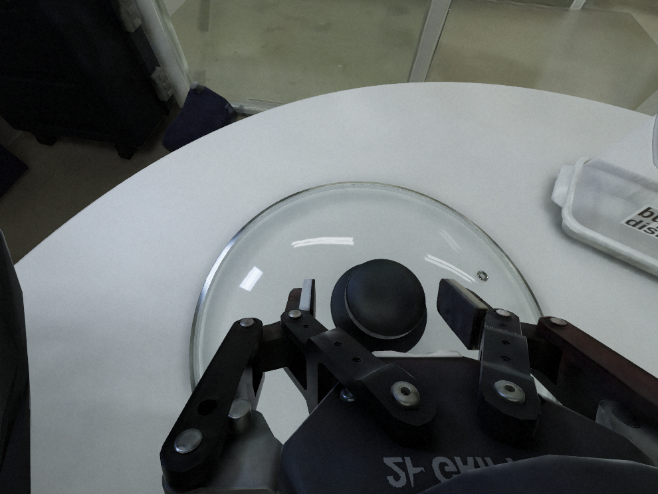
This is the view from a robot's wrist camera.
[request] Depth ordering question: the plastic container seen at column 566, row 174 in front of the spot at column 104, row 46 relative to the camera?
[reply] yes
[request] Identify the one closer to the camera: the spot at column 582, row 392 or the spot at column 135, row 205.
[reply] the spot at column 582, row 392
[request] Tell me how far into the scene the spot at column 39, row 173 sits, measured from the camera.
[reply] 118.9 cm
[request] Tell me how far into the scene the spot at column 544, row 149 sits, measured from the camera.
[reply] 30.2 cm
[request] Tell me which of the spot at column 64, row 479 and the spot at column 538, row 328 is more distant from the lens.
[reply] the spot at column 64, row 479
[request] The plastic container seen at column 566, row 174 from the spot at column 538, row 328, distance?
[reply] 22.2 cm
